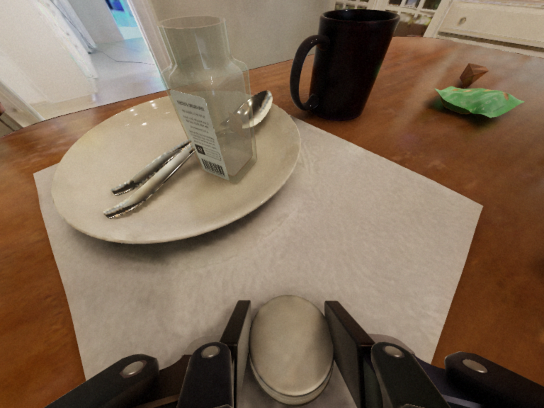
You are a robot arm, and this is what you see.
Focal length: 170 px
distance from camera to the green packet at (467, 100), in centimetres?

approx. 24.3cm

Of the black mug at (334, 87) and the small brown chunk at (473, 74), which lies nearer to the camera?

the black mug

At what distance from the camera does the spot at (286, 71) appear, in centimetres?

approx. 35.7cm

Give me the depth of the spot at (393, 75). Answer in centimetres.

approx. 33.7cm

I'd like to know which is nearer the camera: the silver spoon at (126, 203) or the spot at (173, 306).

the spot at (173, 306)

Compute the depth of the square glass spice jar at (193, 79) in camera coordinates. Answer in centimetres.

approx. 10.1cm

